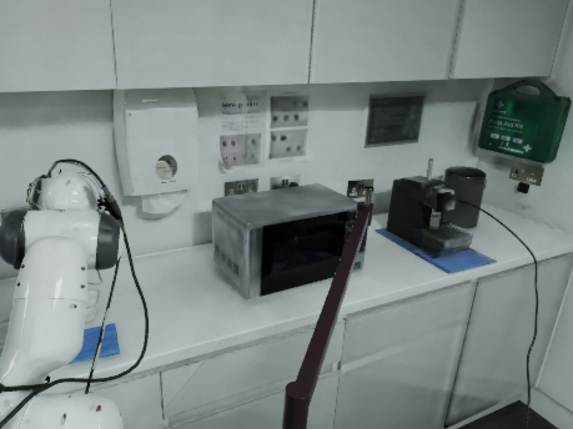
deeper of the towel dispenser @ (141, 131) and the mat @ (445, 263): mat
true distance the base cabinet door @ (386, 375) to the towel dispenser @ (141, 131) (m): 1.2
camera proximity the silver microwave @ (279, 226) vs the base cabinet door @ (386, 375): silver microwave
more remote of the drawer @ (237, 379) and the spot at pixel (381, 45): spot at pixel (381, 45)
depth at the spot at pixel (81, 312) (m): 0.7
the spot at pixel (89, 276) distance to camera (m): 1.5
